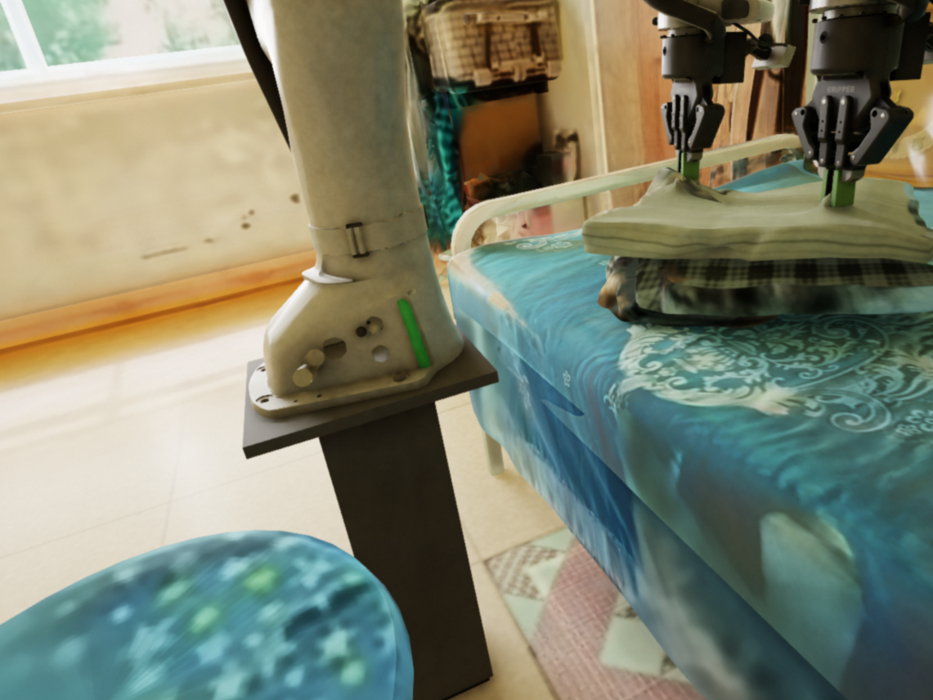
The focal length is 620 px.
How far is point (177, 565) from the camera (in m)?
0.388
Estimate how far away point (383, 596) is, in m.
0.353
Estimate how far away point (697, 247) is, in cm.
65.6
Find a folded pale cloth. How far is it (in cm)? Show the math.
Pixel: (788, 222)
Edges: (601, 212), (921, 218)
Size in the image = √((921 − 601)² + (218 − 212)²) = 320 px
Real size ≈ 34.4 cm
Depth = focal length × real size / size in the image = 620 × 34.4 / 320 = 66.7 cm
